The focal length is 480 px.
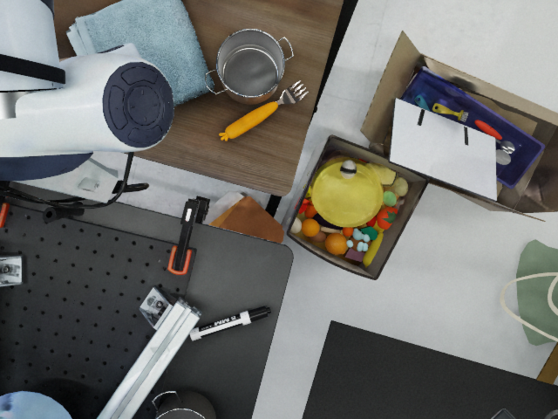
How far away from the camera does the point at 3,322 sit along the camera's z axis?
67.3 cm

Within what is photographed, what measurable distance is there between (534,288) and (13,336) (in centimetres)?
139.5

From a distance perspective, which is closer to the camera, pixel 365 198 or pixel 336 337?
pixel 365 198

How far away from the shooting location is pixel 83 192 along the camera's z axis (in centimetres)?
54.5

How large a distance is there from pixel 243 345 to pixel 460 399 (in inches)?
41.00

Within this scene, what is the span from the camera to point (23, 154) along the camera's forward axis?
366 millimetres

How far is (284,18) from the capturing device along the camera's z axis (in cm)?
73.3

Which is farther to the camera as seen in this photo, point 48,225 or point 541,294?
point 541,294

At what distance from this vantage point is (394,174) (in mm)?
1251

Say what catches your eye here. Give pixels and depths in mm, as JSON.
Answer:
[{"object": "silver metal pot", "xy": [245, 77], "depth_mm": 730}, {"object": "orange handled fork", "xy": [286, 98], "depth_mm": 731}, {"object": "board marker", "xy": [246, 317], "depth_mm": 691}]

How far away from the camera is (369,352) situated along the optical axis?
4.757ft

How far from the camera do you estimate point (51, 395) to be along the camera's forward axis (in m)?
0.679

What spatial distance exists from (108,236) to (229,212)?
0.668m

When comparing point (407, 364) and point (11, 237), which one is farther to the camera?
point (407, 364)

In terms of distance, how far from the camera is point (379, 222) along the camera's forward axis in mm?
1284

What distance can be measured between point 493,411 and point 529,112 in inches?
35.08

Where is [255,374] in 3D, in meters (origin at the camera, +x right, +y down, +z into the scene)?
(-0.034, 0.245, 0.711)

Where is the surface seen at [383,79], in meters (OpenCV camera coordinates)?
(0.256, -0.319, 1.190)
